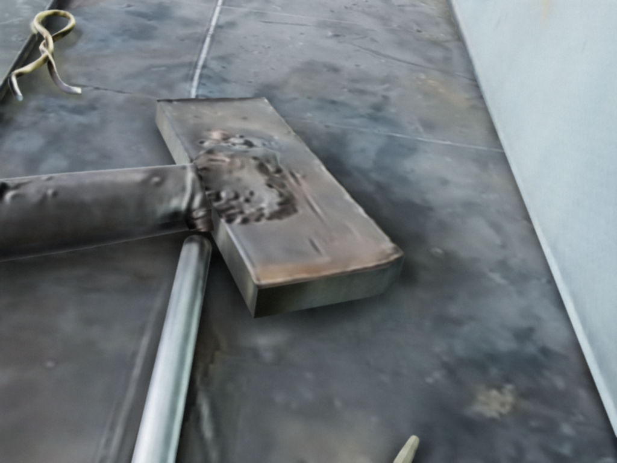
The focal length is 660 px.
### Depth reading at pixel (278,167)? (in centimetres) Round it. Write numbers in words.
Twenty-three centimetres.

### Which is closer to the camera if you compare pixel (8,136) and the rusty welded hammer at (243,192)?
The rusty welded hammer at (243,192).

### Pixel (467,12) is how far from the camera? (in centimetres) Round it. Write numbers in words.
Forty centimetres.

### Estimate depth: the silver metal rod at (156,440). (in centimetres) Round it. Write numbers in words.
Fifteen centimetres.

